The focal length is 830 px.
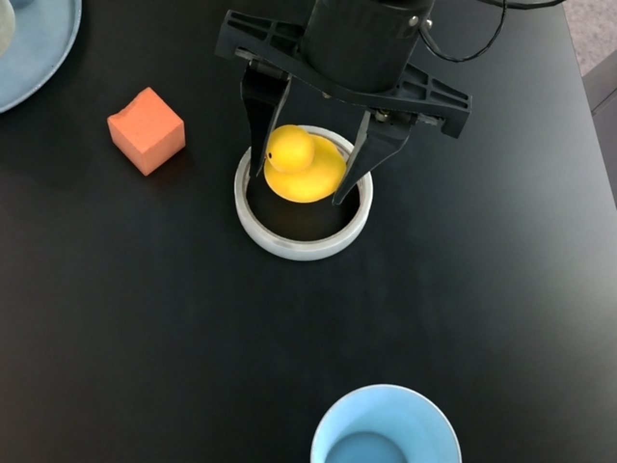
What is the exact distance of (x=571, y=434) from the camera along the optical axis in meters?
0.505

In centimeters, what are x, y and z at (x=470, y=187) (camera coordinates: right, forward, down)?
(11.0, 56.3, -3.0)

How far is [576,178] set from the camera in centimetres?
57.1

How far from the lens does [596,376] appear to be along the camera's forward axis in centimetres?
51.9

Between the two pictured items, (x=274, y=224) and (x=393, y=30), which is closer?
(x=393, y=30)

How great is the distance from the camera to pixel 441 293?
1.750 ft

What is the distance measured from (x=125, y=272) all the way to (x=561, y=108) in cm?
32.3

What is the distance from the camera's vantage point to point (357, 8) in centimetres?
40.3

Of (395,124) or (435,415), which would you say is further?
(395,124)

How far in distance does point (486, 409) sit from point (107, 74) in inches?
13.30

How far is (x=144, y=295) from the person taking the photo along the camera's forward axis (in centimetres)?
52.1

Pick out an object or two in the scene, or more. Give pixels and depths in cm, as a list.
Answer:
- yellow toy duck (302,170): 48.8 cm
- orange block (154,123): 52.9 cm
- white tape roll (334,246): 52.4 cm

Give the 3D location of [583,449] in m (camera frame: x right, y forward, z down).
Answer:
(0.167, 0.502, 0.132)

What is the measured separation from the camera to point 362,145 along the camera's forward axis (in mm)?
459

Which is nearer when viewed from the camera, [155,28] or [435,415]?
[435,415]

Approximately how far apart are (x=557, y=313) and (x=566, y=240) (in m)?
0.052

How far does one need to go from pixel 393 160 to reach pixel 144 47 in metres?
0.193

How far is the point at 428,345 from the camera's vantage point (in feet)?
1.707
